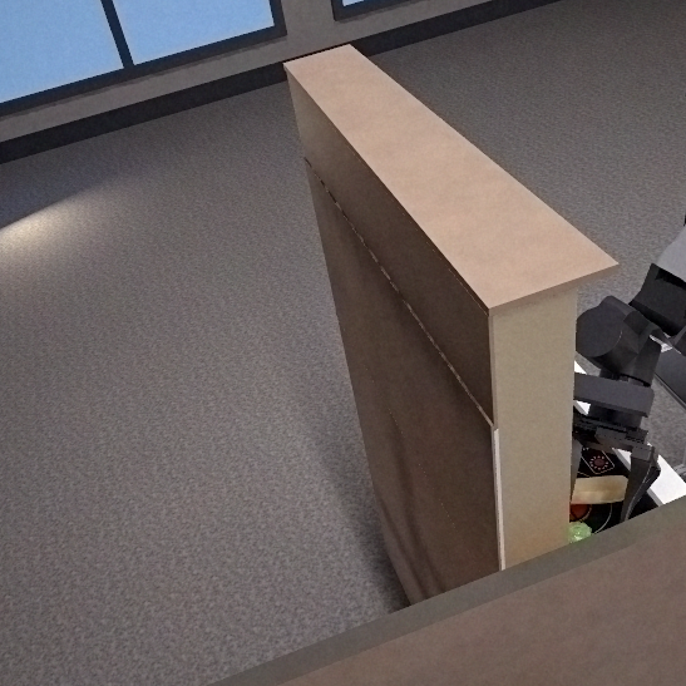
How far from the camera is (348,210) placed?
99.6 centimetres

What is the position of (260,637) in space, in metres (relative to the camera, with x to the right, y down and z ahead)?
(-0.175, 0.625, 1.666)

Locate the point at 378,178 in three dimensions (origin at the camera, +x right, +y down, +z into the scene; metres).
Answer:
(0.036, -0.166, 0.806)

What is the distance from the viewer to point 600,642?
0.88 metres

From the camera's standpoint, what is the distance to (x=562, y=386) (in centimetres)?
70.0

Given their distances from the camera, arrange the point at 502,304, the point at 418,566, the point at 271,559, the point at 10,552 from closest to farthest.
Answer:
the point at 502,304, the point at 418,566, the point at 271,559, the point at 10,552

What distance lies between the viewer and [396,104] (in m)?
0.93

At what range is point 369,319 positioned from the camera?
1079mm

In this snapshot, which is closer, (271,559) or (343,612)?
(343,612)

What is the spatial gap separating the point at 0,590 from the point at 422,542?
3.783 ft

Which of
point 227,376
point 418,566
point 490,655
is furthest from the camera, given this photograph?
point 227,376

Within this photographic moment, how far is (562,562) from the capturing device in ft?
2.54

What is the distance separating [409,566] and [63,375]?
4.703 ft

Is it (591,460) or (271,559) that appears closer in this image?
(591,460)

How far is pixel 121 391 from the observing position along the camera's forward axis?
236.4cm

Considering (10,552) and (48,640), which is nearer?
(48,640)

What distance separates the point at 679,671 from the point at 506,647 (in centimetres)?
30.8

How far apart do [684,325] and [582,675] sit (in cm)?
41.4

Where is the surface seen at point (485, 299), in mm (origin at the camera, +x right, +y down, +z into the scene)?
(112, -34, 624)

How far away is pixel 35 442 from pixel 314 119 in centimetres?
160.3

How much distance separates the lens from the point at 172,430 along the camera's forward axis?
2198 millimetres

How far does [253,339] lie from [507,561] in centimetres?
169.8

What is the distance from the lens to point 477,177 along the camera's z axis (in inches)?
30.32
